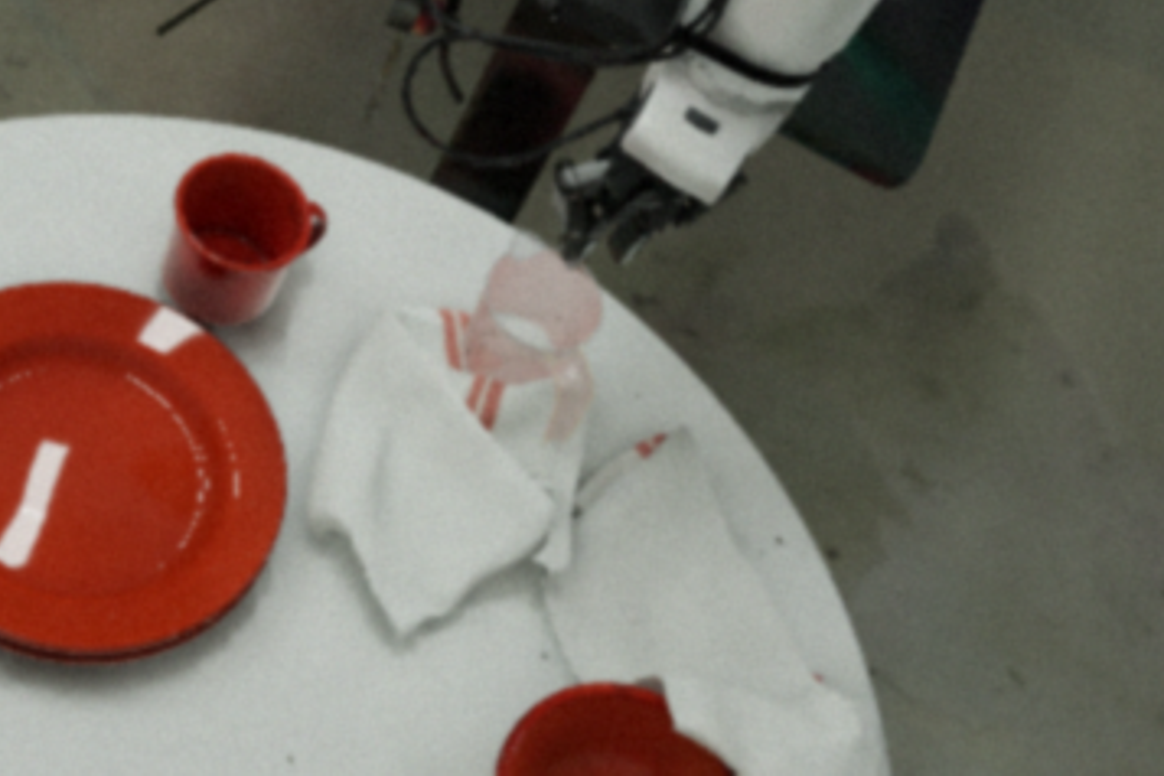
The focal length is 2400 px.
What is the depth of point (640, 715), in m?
1.493
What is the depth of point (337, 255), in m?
1.664
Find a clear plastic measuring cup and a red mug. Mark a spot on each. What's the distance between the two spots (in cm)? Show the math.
Clear plastic measuring cup: pixel (533, 275), depth ≈ 162.8 cm
Red mug: pixel (259, 197), depth ≈ 160.8 cm
Offset in the image plane ≈ 19.1 cm
Depth offset = 162.8 − 160.8 = 2.0 cm
Straight-line distance = √(offset in the image plane² + depth offset²) = √(19.1² + 2.0²) = 19.2 cm
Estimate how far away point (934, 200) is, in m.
2.905
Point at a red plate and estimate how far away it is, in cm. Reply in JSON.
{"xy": [57, 425], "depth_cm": 150.9}
